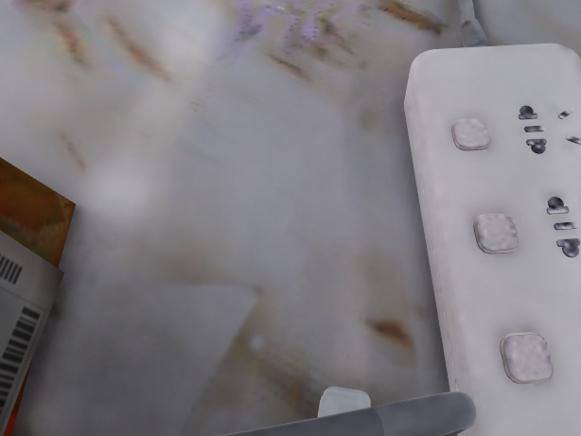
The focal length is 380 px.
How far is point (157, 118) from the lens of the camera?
0.206 metres

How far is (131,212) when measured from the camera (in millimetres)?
185

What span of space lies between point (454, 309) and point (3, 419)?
15.1 centimetres

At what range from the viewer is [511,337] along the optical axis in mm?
108

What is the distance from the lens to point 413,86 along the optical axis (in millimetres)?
159

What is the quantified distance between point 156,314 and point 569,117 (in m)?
0.185

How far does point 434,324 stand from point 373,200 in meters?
0.060

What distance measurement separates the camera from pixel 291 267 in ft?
0.531

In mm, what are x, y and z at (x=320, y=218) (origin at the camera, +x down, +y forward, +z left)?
(1, 169, -15)

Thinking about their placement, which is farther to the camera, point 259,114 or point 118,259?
point 259,114

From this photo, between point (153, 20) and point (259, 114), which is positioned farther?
point (153, 20)

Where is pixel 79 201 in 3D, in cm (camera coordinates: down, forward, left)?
(-0.7, 19.1, 9.2)

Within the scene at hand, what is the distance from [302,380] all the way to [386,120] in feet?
0.413

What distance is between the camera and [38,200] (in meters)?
0.169

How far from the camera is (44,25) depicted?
0.814 ft

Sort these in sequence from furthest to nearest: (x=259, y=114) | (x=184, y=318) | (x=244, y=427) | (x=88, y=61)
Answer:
(x=88, y=61)
(x=259, y=114)
(x=184, y=318)
(x=244, y=427)

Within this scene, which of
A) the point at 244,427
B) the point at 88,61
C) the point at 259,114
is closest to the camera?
the point at 244,427

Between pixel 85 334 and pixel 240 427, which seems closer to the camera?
pixel 240 427

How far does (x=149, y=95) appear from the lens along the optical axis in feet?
0.702

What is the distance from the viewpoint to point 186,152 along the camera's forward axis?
7.67 inches

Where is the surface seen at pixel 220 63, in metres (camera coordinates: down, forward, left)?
(-0.084, 0.217, 0.035)

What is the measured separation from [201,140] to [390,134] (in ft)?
0.304

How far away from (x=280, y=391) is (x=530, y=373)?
86 millimetres
